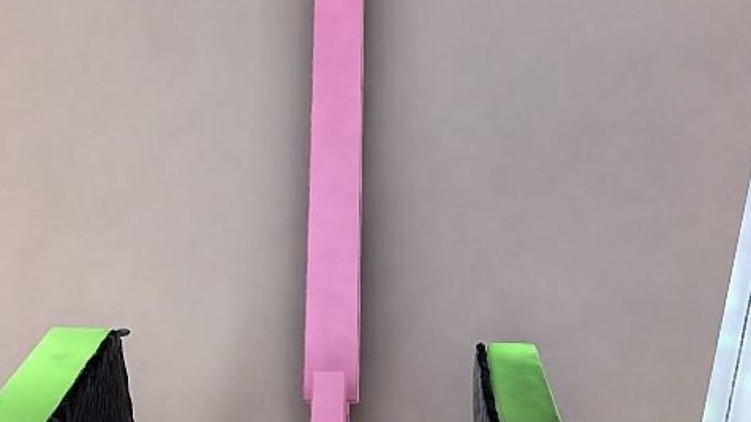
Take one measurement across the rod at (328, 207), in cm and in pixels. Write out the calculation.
True size ~ 1.0 cm
Opposite edges: (308, 207), (361, 209)
Size in pixels = sqrt((361 - 308)**2 + (209 - 207)**2) = 53 px
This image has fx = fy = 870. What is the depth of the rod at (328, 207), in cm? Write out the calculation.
Depth = focal length * true size / size in pixels = 870 * 1.0 / 53 = 16.4 cm
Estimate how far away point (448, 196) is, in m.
0.183
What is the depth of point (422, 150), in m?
0.186
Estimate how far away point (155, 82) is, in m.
0.189
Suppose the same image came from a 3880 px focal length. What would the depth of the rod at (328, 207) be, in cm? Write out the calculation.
Depth = focal length * true size / size in pixels = 3880 * 1.0 / 53 = 73.2 cm
